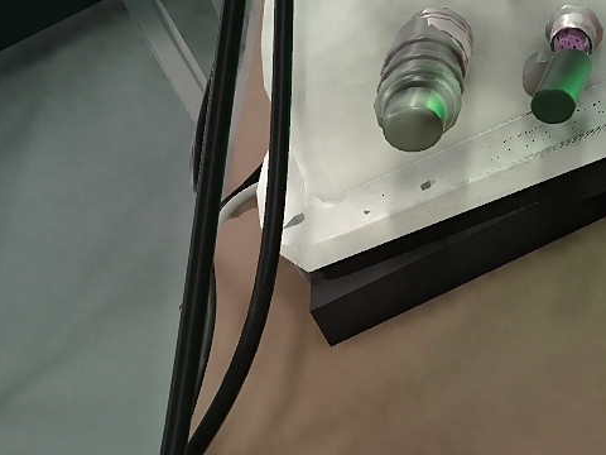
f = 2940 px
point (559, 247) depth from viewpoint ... 92.7 cm.
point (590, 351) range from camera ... 85.5 cm.
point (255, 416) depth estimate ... 93.4 cm.
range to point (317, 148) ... 95.6 cm.
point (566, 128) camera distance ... 92.2 cm.
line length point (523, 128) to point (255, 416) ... 12.5 cm.
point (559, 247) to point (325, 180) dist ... 8.5 cm.
